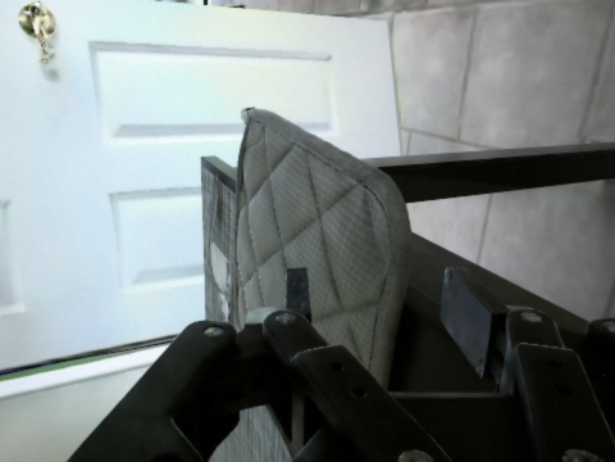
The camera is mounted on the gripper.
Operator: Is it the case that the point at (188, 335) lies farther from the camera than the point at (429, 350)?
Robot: no
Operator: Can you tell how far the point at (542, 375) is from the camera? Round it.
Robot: 9 centimetres
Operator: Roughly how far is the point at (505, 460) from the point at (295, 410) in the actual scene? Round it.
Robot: 4 centimetres
